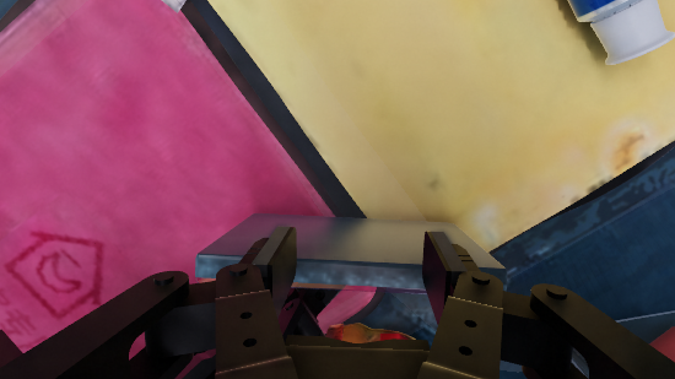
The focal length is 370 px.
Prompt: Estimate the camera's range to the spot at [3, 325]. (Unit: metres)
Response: 0.28

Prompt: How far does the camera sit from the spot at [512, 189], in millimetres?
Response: 227

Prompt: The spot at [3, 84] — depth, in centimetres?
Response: 24

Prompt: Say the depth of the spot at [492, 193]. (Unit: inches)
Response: 9

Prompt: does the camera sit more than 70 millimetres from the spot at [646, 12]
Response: Yep.

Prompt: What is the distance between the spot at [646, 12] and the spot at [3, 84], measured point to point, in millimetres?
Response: 364

